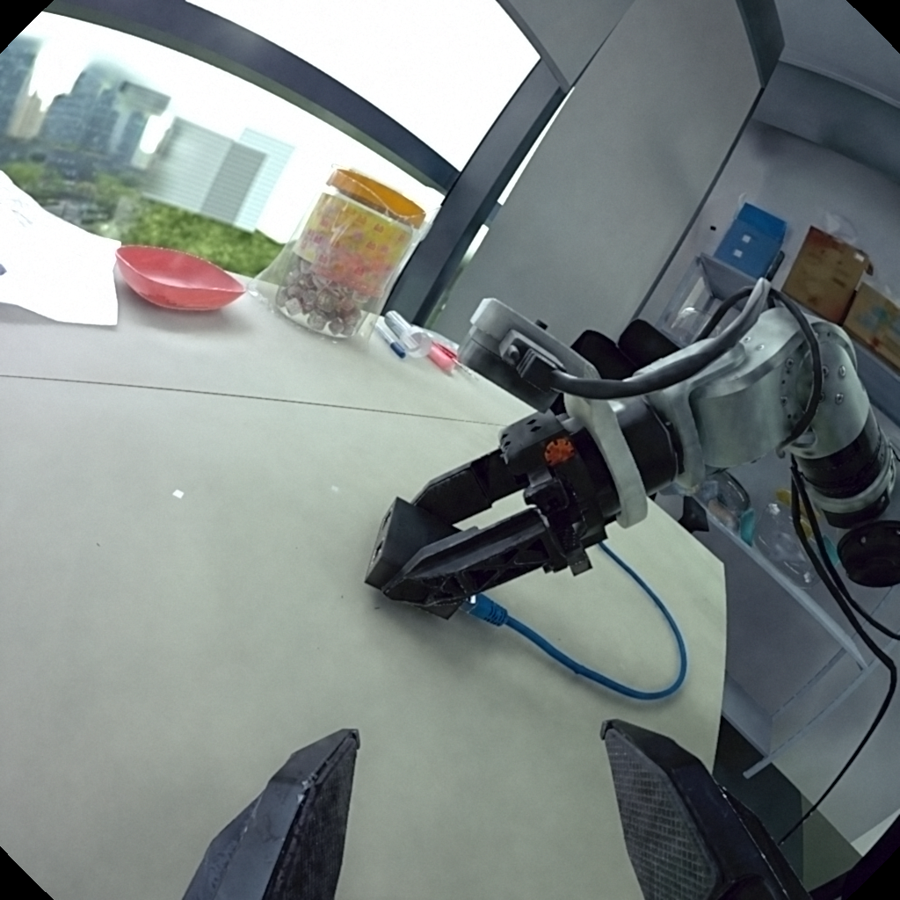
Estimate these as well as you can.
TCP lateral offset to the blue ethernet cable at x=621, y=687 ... Right: 9.2 centimeters.
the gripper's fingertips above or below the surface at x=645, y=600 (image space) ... Below.
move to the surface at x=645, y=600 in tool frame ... Right: 17.2 centimeters, down: 9.6 centimeters and forward: 25.0 centimeters.
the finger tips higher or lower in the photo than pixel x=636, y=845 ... Higher.
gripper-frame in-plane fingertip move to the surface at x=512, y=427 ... Right: 2.2 centimeters and up: 6.4 centimeters.
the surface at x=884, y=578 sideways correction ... Right: 26.9 centimeters.
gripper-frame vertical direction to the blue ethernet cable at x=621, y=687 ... Down.
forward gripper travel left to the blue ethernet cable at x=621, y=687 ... 11.5 centimeters.
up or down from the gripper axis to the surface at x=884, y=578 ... Down.
